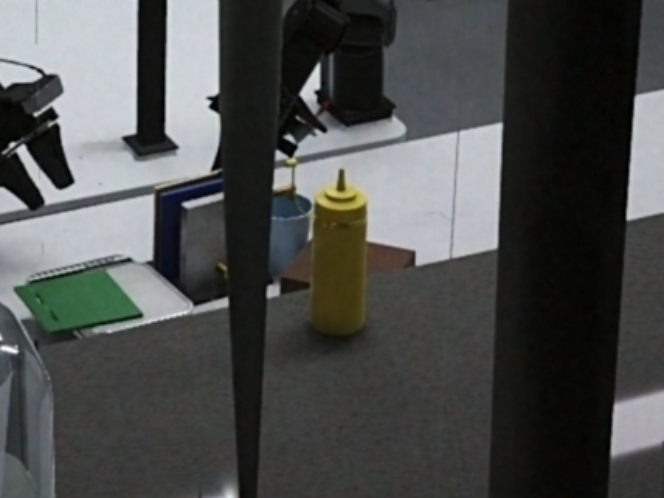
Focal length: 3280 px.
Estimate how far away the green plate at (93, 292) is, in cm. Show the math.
Real size ≈ 12.4 cm
Edges: (29, 311), (126, 293)
Size in the image = √((126 - 29)² + (311 - 293)²) = 99 px
Distance from the camera = focal length × real size / size in the image = 3280 × 12.4 / 99 = 410.8 cm
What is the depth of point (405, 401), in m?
3.606
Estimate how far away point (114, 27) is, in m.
4.756
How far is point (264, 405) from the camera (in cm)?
359.8
